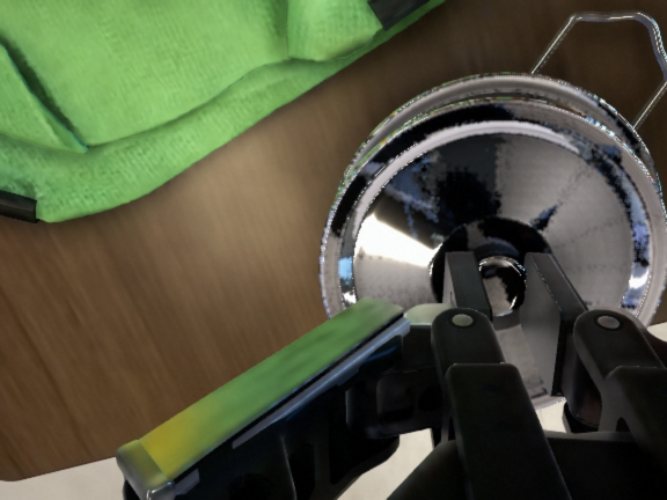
From where the picture was taken, the spot at pixel <112, 333> is about 9.6 inches away.
Between the spot at pixel <662, 405> and the spot at pixel <115, 95>, the one lying at greater depth is the spot at pixel <115, 95>.
Along the camera's viewing axis, the spot at pixel <576, 178> is 6.3 inches out.
